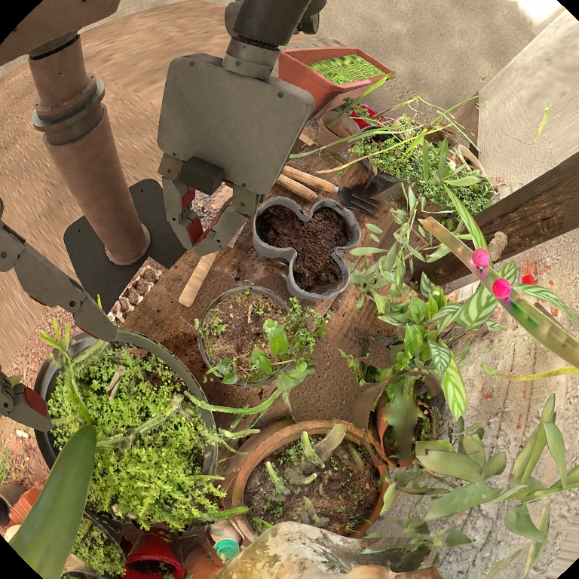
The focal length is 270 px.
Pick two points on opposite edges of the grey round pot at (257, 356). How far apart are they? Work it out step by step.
Physical size ≈ 13.0 cm
Edge pixels: (255, 387), (267, 288)
Apparent size = sqrt((267 - 255)^2 + (387 - 288)^2) = 100 px
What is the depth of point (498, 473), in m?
0.197
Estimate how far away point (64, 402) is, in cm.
23.4
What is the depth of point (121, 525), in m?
0.228
